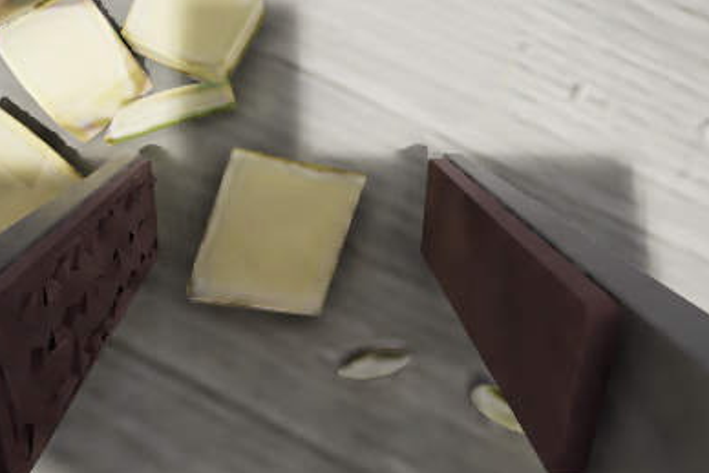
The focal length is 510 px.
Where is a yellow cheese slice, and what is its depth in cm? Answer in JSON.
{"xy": [254, 247], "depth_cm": 10.1}
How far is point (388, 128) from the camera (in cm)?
11.6
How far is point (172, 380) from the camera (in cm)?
10.1
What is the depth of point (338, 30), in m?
0.123
